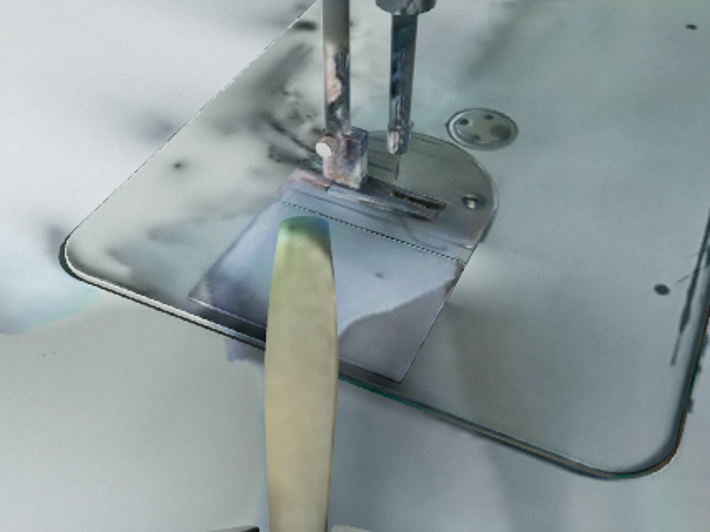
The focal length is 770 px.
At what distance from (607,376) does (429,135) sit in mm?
104

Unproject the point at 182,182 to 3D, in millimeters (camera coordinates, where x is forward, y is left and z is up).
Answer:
(241, 54, 26)

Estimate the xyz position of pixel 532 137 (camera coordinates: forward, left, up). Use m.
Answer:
(0.258, -0.059, 0.043)

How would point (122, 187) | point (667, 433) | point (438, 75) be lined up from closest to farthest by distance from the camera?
point (667, 433) < point (122, 187) < point (438, 75)

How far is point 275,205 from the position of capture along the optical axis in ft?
0.76

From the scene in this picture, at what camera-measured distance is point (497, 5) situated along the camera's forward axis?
1.050 feet

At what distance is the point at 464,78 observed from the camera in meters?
0.28

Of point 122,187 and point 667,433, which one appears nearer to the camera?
point 667,433

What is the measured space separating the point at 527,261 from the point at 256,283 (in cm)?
7.6

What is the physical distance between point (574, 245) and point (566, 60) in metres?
0.10

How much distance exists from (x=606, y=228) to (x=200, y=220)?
12.0cm

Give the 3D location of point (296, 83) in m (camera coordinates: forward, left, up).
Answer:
(0.279, 0.021, 0.066)

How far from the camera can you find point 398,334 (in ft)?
0.65

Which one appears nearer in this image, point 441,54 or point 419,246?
point 419,246

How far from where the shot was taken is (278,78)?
282mm

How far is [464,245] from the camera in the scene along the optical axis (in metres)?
0.22

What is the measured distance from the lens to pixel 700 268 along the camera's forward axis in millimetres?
216

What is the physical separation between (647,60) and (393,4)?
0.15 metres

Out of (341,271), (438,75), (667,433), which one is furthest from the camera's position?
(438,75)

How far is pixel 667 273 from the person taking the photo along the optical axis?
214 millimetres

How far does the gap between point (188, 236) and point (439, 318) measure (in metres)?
0.08

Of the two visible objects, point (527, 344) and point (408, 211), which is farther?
point (408, 211)

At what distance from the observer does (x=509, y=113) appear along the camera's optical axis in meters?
0.27
